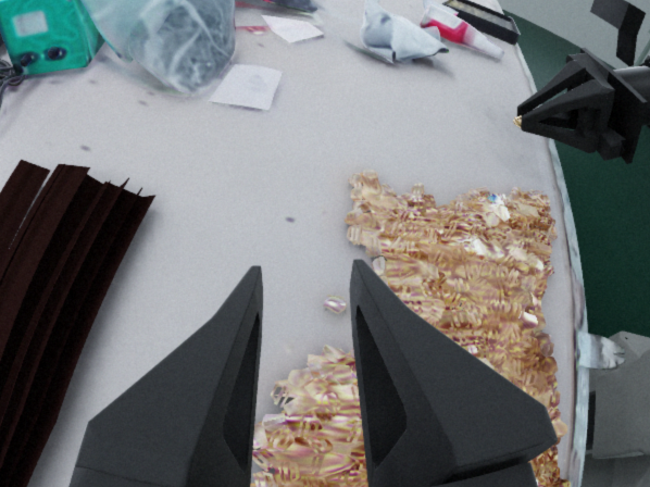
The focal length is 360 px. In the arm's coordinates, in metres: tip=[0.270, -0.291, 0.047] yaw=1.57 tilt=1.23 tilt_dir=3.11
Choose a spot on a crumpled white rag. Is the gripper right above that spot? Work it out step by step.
Crumpled white rag: pixel (378, 24)
Going straight down, the gripper lands at: (289, 342)
Error right in the image ≈ 0.086 m
Error up in the image ≈ 0.312 m
Image right, in the arm's axes = (cos(yaw), sin(yaw)) = (cos(1.57), sin(1.57)) = (0.001, 1.000)
Image up, in the arm's axes = (-sin(yaw), cos(yaw)) = (-1.000, 0.001)
Move = error right × image right + error up × image up = 0.086 × (0.001, 1.000) + 0.312 × (-1.000, 0.001) = (-0.312, 0.086) m
Goal = tip + move = (0.270, -0.291) + (-0.312, 0.086) = (-0.042, -0.205) m
Length of the move = √((-0.312)² + 0.086²) = 0.324 m
Lined up (within 0.02 m)? 0.324 ≥ 0.02, so no
